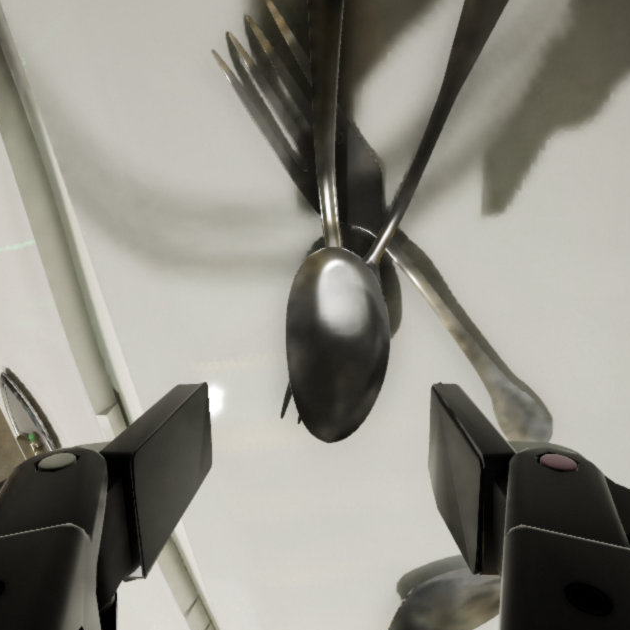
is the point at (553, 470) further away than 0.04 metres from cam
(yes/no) yes
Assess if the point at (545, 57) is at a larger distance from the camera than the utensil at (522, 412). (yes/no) no
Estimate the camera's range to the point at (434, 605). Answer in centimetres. 21.5
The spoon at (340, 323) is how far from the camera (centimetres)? 16.2
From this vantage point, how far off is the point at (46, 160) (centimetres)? 18.1
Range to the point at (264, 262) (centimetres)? 16.0
